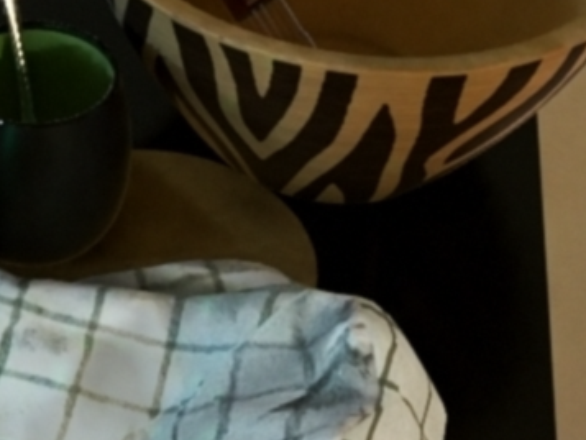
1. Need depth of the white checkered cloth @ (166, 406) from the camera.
718 mm
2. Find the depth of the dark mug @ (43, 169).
725 mm
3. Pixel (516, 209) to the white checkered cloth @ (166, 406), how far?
275 mm
